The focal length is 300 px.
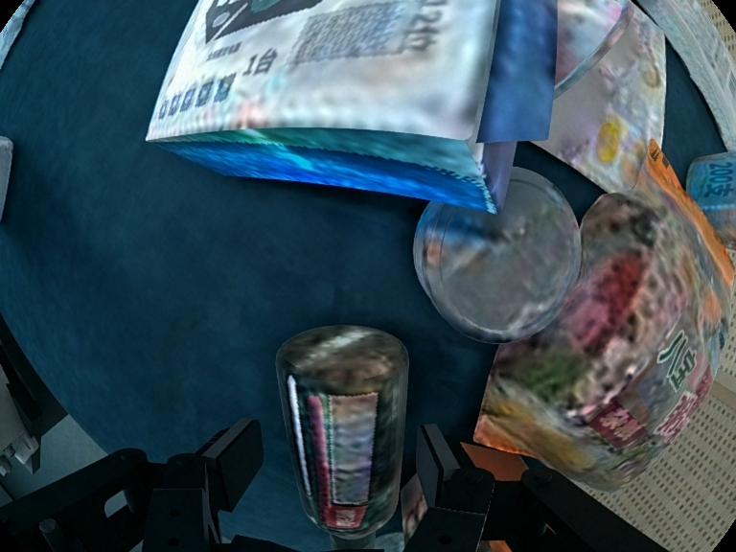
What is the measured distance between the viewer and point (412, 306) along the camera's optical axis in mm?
133

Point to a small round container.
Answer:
(515,261)

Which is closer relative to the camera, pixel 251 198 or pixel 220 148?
pixel 220 148

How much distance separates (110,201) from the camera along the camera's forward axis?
120mm

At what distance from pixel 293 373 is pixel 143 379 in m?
0.127

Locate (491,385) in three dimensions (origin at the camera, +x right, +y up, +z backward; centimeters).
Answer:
(5.8, -5.1, -12.8)

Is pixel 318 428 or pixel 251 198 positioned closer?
pixel 318 428

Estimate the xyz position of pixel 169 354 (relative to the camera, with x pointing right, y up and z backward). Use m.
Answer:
(-0.108, -0.043, -0.137)

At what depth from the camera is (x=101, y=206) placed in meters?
0.120

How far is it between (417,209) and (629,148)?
127 millimetres

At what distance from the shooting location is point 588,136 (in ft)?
0.364

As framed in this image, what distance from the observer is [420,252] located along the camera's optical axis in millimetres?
111

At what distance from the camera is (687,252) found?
0.289 ft

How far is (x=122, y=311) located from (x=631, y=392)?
252 mm

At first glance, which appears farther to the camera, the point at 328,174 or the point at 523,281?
the point at 523,281

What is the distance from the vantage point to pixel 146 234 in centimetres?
12.4

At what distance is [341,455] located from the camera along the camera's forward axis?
0.091 meters

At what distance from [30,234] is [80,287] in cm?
7.9
